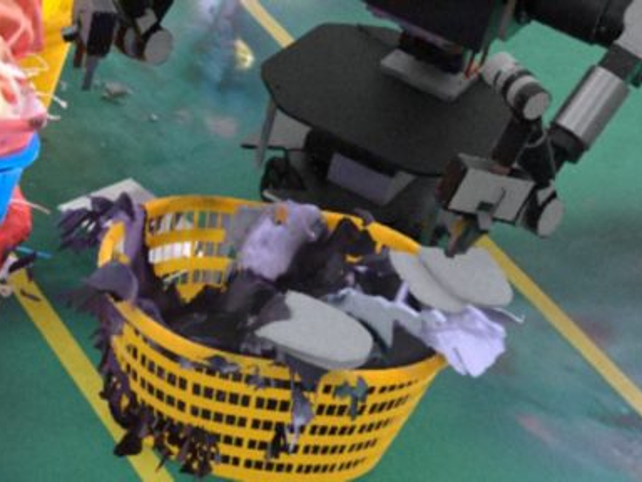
<question>Find the distance between the yellow basket at [428, 365] and the camera.
a: 4.38 metres
b: 1.82 metres
c: 2.82 metres</question>
<answer>c: 2.82 metres</answer>
<question>Does the camera see the pink basket at [0, 141] from a shorter distance than the spot at pixel [432, 223]?
a: Yes
b: No</question>
<answer>a: Yes</answer>
<question>I want the depth gap: how far behind the spot at pixel [408, 320] is the spot at pixel [428, 10]?
a: 1.03 metres
b: 2.09 metres
c: 0.51 metres
d: 4.22 metres</question>
<answer>c: 0.51 metres</answer>
<question>Please determine whether the spot at pixel [437, 161] is closer to the camera than the spot at pixel [283, 374].
a: No
b: Yes</question>
<answer>a: No</answer>
<question>Along the viewing direction, how far away is the spot at pixel [291, 461]?
a: 6.03 metres
b: 1.39 metres
c: 2.90 metres
d: 12.57 metres</question>
<answer>c: 2.90 metres</answer>
<question>Find the depth of the spot at pixel [544, 216].
a: 1.92 metres
b: 0.78 metres
c: 1.22 metres
d: 3.01 metres</question>
<answer>d: 3.01 metres</answer>
